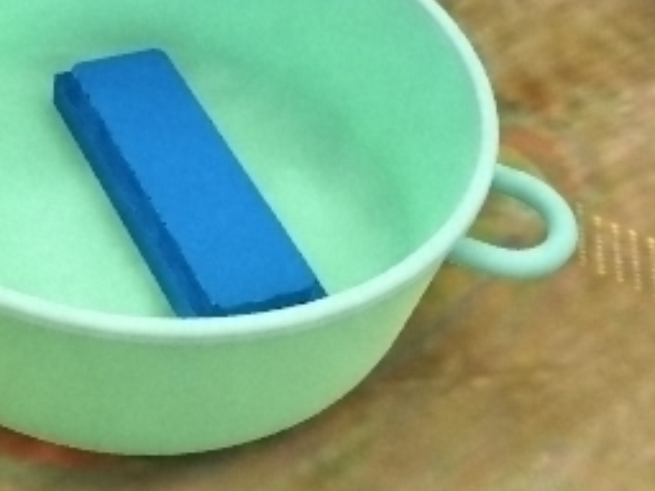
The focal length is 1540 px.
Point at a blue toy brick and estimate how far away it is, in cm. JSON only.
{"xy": [211, 223], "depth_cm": 35.9}
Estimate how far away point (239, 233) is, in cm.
35.8
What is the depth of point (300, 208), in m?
0.39
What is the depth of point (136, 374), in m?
0.29
